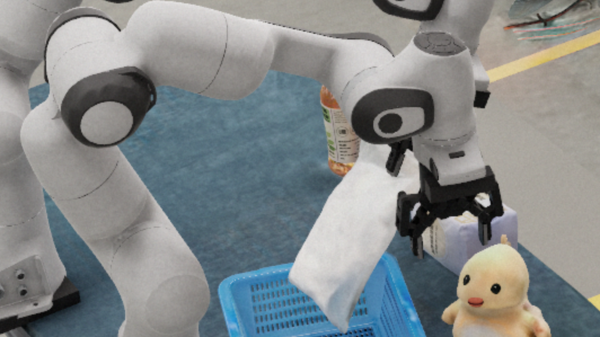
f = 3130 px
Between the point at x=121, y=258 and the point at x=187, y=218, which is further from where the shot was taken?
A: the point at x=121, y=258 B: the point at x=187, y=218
B: the point at x=187, y=218
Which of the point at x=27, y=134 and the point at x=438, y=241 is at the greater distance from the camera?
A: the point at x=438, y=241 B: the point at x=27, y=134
A: the point at x=438, y=241
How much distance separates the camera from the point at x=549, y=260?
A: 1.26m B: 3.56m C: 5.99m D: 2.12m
C: 5.99m
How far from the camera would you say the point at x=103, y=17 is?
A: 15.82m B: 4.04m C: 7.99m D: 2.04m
B: 4.04m
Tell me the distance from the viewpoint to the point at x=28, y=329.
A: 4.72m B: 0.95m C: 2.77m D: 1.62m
A: 4.72m
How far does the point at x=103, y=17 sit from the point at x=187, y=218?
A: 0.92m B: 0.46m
A: 0.92m
